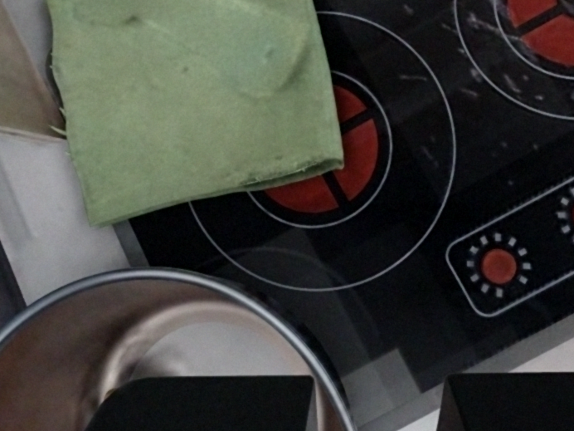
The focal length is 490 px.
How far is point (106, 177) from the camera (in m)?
0.186
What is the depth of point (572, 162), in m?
0.177
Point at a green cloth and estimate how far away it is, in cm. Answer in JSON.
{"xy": [163, 61], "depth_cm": 18.9}
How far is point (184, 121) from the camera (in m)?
0.186
